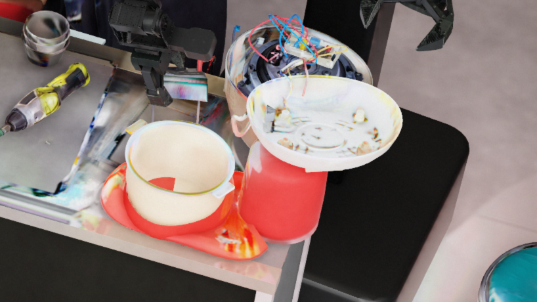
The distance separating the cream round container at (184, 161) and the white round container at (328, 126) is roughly 0.28 m.
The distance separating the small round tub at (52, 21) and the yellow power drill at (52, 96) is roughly 0.21 m.
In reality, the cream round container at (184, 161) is 0.19 m wide.
